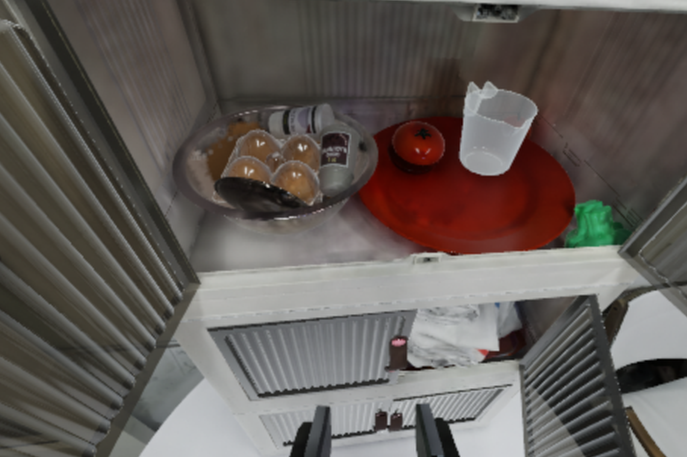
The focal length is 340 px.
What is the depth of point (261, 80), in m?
0.450
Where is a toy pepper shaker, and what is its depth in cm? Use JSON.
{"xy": [335, 161], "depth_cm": 33.6}
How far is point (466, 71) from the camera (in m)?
0.478
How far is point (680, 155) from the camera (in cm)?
29.8
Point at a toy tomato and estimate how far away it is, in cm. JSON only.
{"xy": [410, 150], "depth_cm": 41.3}
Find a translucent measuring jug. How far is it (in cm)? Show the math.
Location: (512, 112)
Opposite edges: (473, 172), (506, 90)
Size in the image = sqrt((506 - 473)^2 + (172 - 90)^2) = 88 px
True size ≈ 11.0 cm
Distance = focal length * true size / size in the image = 340 * 11.0 / 88 = 42.5 cm
